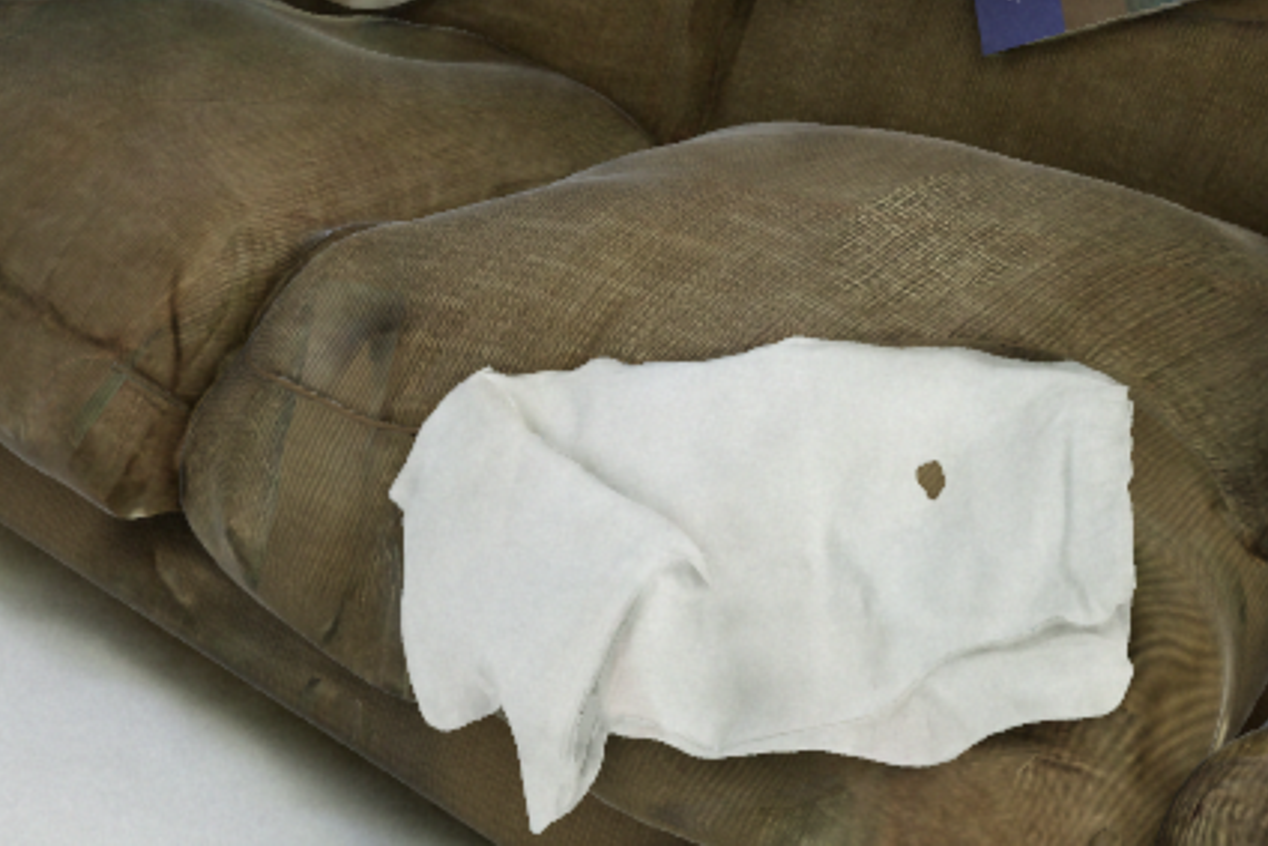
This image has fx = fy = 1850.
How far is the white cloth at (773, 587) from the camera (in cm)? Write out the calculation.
True size ≈ 18.1 cm
Opposite edges: (750, 351), (790, 749)
Apparent size = √((790 − 750)² + (749 − 351)²) = 400 px
Distance from the camera = focal length × true size / apparent size = 1850 × 18.1 / 400 = 83.7 cm
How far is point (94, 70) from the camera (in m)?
1.178
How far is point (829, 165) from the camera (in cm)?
101.6
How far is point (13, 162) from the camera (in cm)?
112.5
